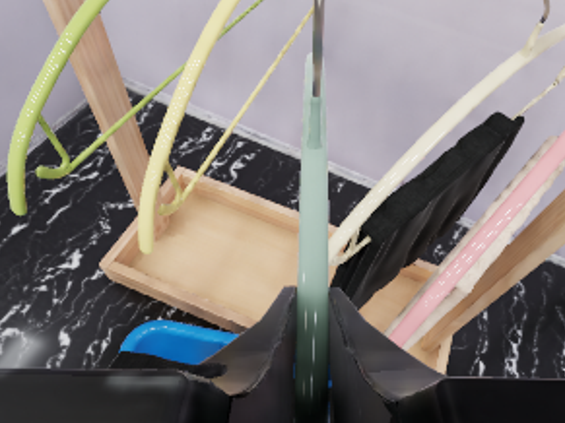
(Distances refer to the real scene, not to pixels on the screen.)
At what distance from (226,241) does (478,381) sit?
72.2 cm

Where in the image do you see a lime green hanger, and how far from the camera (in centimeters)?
(82,14), 30.0 centimeters

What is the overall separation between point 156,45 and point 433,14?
589mm

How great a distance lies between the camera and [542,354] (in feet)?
2.075

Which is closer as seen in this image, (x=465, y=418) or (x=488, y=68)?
(x=465, y=418)

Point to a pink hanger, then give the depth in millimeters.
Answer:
(470, 249), 233 millimeters

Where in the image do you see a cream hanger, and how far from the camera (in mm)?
(400, 169), 264 mm

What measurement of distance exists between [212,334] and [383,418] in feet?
1.615

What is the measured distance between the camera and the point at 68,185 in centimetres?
81.2

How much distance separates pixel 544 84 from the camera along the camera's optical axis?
585mm

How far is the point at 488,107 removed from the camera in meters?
0.652

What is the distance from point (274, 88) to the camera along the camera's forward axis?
0.842 metres

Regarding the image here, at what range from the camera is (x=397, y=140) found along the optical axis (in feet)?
2.590

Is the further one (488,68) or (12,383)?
(488,68)

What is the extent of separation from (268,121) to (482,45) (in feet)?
1.532

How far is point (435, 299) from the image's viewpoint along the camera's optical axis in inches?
9.33

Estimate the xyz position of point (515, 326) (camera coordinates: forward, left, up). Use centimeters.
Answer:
(66.1, -43.0, -21.4)

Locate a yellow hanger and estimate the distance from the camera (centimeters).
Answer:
(158,167), 29.0 centimeters

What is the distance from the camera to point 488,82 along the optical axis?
10.50 inches

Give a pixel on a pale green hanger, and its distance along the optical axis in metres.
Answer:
(313,328), 0.128 metres

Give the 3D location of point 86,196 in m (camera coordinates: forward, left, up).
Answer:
(0.797, 0.366, 0.020)

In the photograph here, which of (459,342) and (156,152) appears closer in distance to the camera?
(156,152)
